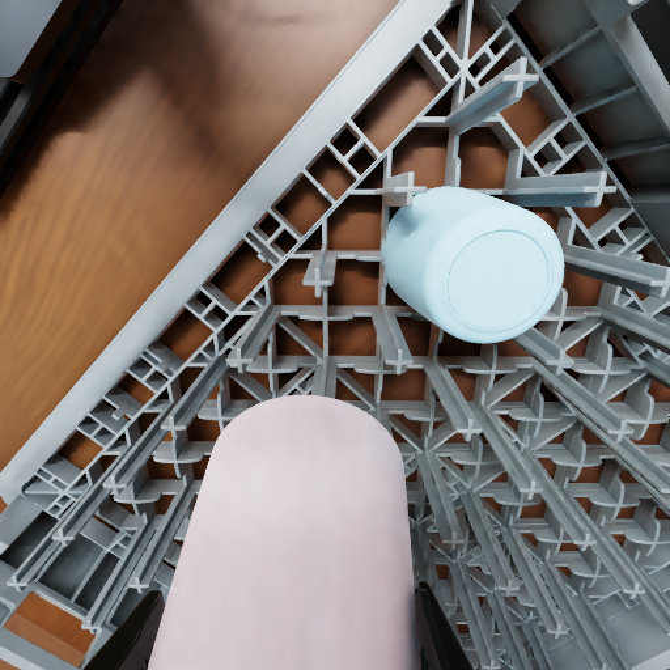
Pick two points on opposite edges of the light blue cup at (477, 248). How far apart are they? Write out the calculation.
Physical size ~ 5.6 cm
Opposite edges: (444, 331), (497, 199)
Size in pixels = sqrt((497 - 444)**2 + (331 - 199)**2) = 142 px
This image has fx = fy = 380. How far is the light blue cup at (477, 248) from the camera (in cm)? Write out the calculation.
Depth = focal length * physical size / size in pixels = 380 * 5.6 / 142 = 15.0 cm
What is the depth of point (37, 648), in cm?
25.4
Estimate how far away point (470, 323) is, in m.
0.156
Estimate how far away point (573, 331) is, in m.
0.258
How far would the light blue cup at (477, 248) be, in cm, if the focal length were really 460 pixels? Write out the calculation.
Depth = focal length * physical size / size in pixels = 460 * 5.6 / 142 = 18.1 cm
